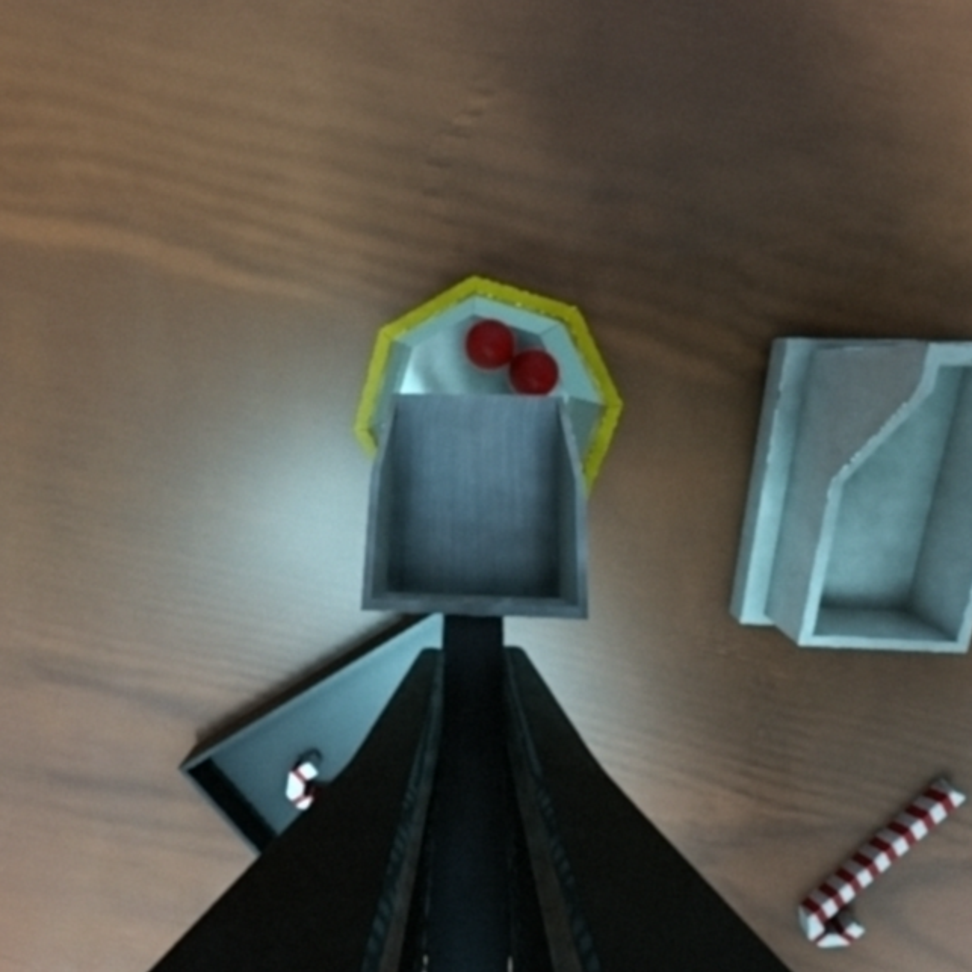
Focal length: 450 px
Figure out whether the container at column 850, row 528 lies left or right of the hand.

It's right for the container at column 850, row 528.

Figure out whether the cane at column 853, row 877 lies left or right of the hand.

It's right for the cane at column 853, row 877.

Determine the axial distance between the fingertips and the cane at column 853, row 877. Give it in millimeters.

Something like 61 millimeters.

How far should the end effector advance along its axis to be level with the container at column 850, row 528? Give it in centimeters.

About 8.9 centimeters, forward only.

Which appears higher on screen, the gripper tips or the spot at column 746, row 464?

In the photo, the spot at column 746, row 464 appears higher than the gripper tips.

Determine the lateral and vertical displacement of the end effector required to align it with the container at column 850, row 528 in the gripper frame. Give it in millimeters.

The gripper should go 143 millimeters right and 16 millimeters down.

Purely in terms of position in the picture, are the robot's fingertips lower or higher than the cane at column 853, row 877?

In the picture, the robot's fingertips appear higher than the cane at column 853, row 877.

